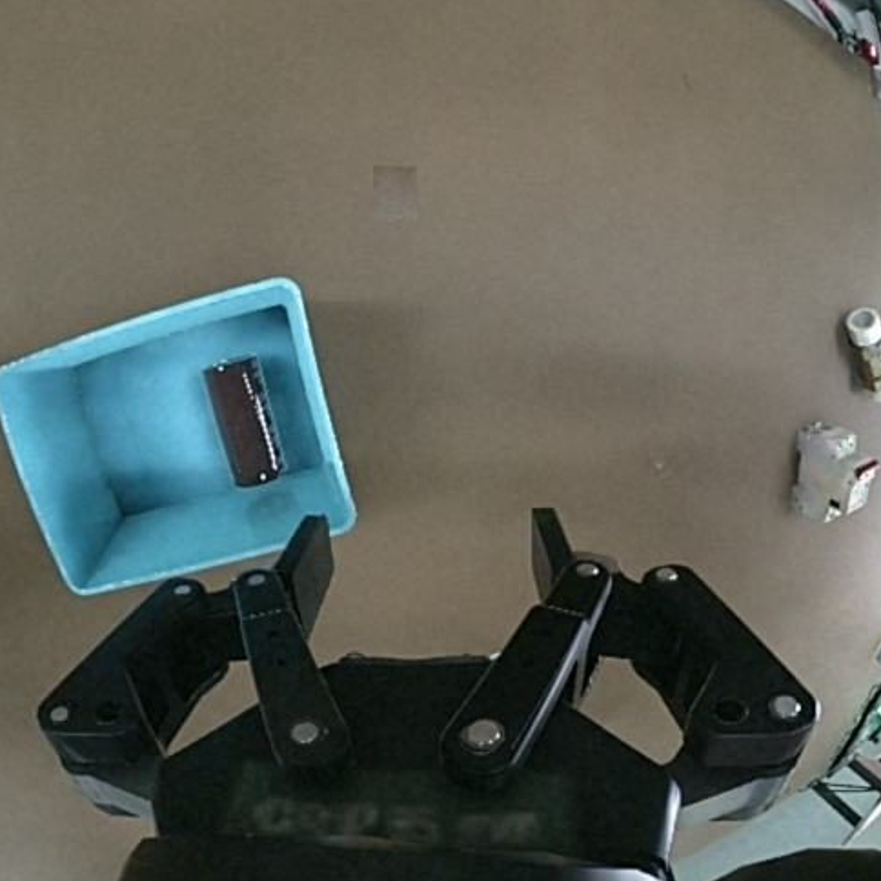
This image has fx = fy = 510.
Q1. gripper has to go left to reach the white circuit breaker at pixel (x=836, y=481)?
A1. no

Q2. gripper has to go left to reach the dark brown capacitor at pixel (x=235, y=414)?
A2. yes

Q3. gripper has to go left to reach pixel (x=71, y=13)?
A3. yes

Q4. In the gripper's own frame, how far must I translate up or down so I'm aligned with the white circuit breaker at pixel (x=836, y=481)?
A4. down 2.4 in

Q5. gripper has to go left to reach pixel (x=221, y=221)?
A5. yes

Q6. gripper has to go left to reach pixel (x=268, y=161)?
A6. yes

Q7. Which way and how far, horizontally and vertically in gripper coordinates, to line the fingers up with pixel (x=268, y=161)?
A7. left 3.5 in, up 5.9 in

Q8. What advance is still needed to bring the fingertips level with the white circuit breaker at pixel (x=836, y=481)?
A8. 6.6 in

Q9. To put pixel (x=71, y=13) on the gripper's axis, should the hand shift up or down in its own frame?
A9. up

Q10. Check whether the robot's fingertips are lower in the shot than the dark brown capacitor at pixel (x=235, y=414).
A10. yes

